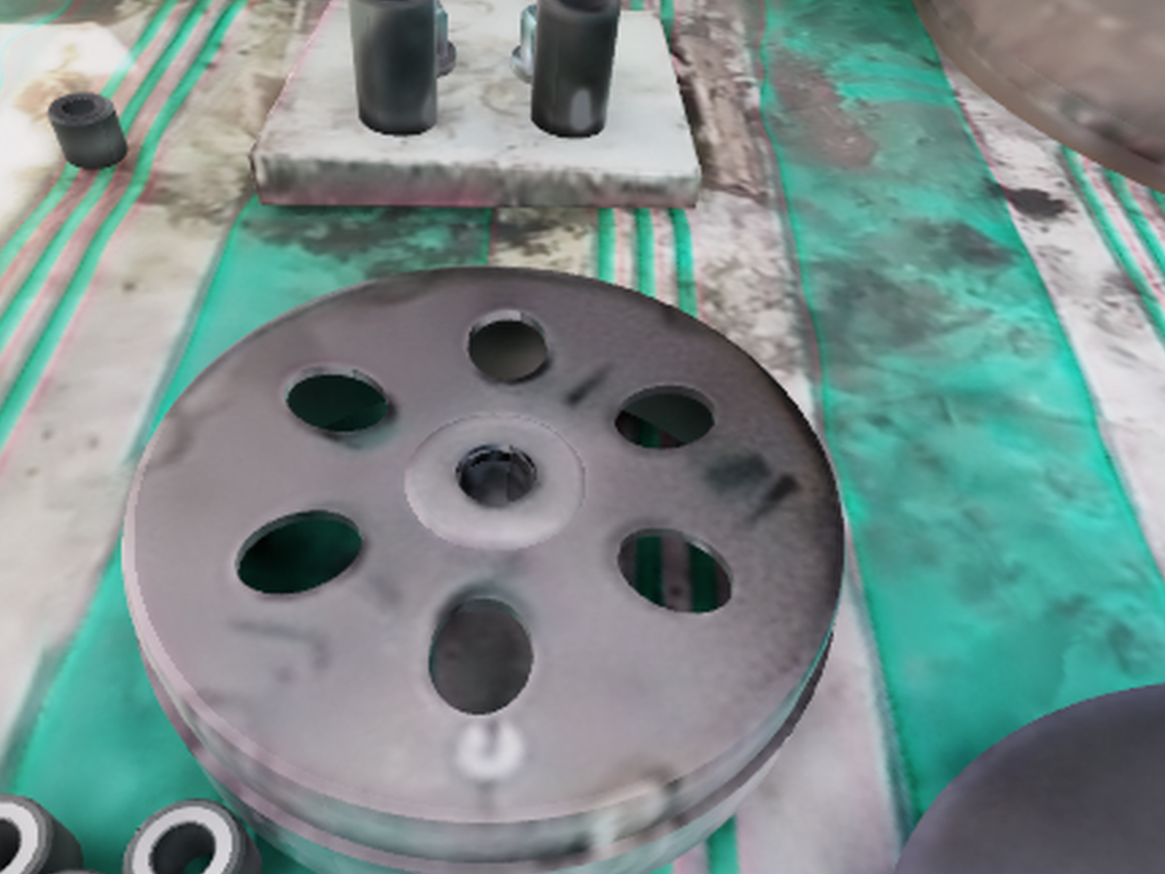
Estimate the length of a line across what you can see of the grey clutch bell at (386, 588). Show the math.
Real size ≈ 12.3 cm
Opposite edges: (124, 588), (844, 588)
Size in pixels = 844 - 124 = 720 px
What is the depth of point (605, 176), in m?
0.277
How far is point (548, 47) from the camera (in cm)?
26.4
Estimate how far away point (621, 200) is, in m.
0.284
